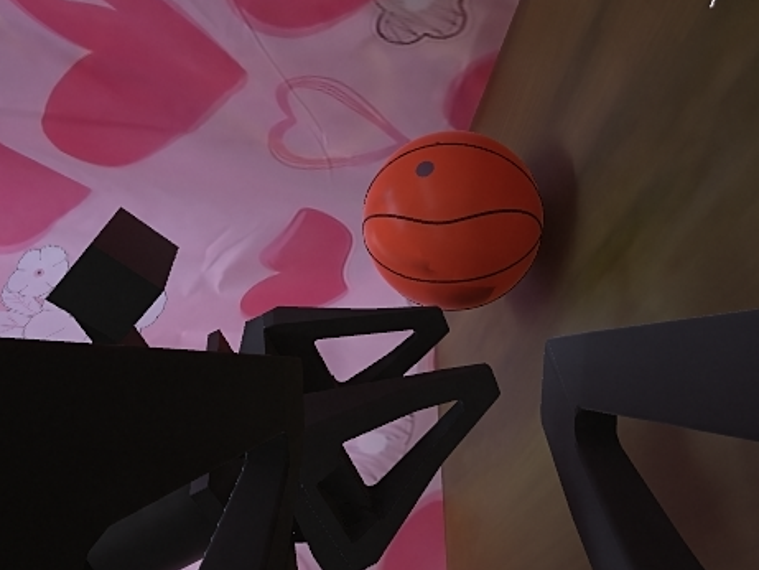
[INFO] breadth of the orange basketball seen at (479, 236): 120 mm
[INFO] the orange basketball seen at (479, 236) depth from viewpoint: 331 mm
